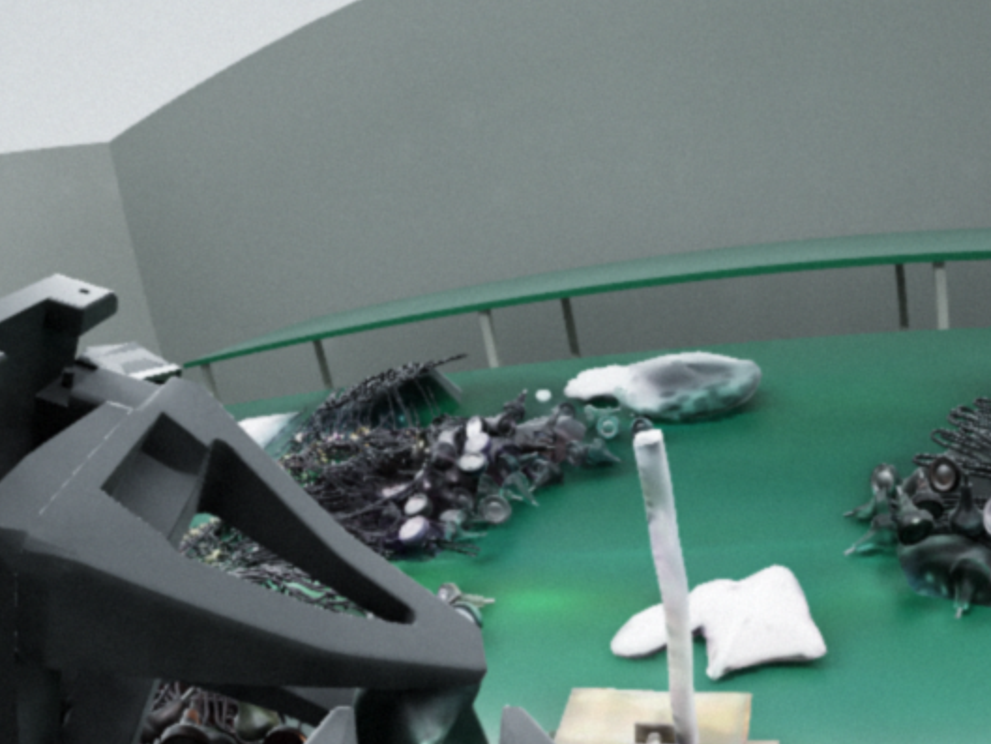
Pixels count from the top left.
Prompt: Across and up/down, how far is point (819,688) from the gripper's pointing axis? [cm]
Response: 20.2 cm to the right, then 14.2 cm down

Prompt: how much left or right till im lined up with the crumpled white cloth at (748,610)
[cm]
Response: 17.7 cm to the right

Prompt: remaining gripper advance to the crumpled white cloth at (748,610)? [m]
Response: 0.207 m

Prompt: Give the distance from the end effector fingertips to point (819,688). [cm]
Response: 29.2 cm

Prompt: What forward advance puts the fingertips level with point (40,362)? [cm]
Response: 3.1 cm

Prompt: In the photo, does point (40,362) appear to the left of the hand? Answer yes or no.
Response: yes

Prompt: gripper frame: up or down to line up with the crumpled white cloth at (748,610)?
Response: down

